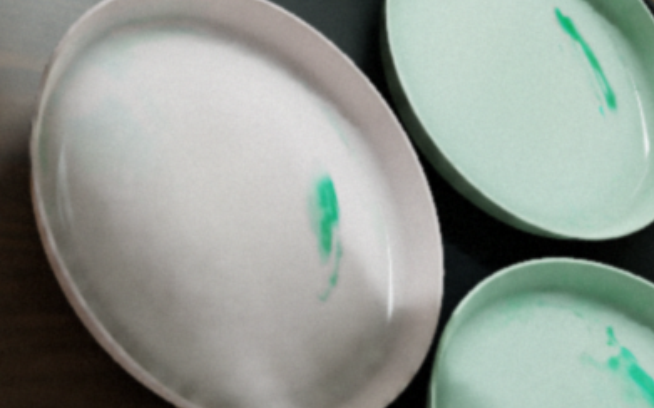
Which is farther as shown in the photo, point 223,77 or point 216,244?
point 223,77

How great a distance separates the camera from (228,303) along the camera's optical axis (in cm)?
33.9

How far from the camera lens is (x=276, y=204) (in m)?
0.37

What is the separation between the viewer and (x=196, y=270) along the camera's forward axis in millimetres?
336

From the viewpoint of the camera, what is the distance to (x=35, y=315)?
32.6 centimetres

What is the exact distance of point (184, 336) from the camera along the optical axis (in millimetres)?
321

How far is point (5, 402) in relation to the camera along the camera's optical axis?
0.31m

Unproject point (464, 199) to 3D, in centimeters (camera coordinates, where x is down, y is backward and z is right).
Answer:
(-0.2, -44.0, 6.4)

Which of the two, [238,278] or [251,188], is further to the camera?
[251,188]

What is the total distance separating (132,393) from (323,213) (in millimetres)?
112

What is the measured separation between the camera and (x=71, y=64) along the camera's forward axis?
0.33m

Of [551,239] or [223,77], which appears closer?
[223,77]

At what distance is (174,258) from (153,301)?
0.02 meters

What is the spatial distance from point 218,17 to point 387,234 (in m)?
0.12

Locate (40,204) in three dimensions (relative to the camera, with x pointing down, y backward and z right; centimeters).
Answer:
(0.0, -28.4, -9.1)

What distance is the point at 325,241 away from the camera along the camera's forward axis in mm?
383

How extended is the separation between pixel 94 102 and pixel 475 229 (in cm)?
19.2
